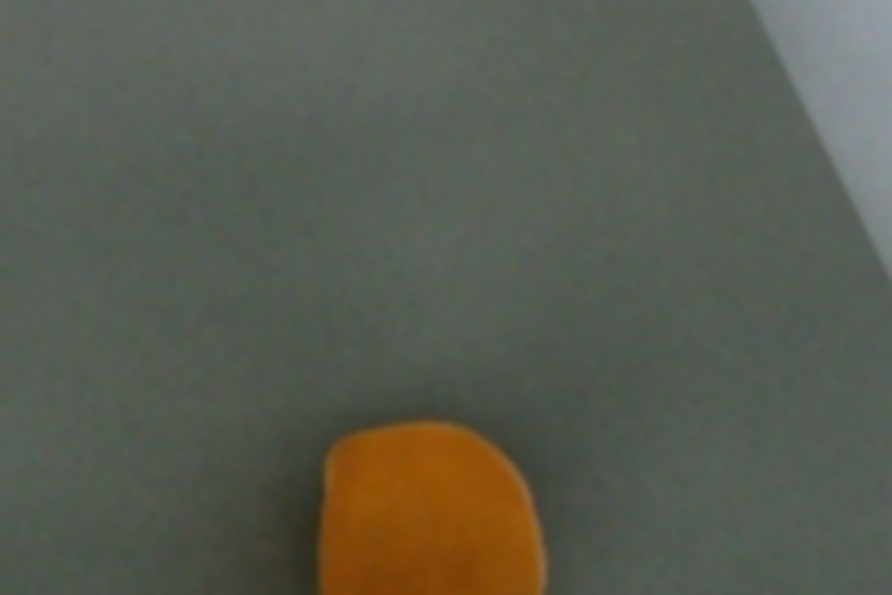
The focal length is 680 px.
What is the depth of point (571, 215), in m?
0.297
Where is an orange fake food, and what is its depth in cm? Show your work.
Position in the image: (418, 523)
Endpoints: (319, 581), (544, 581)
Span in the image = 544 − 319 = 225 px
Actual span ≈ 5.8 cm
Depth = focal length × actual span ÷ span in the image = 680 × 5.8 ÷ 225 = 17.5 cm
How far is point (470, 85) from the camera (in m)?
0.301
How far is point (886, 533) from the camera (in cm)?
29.6
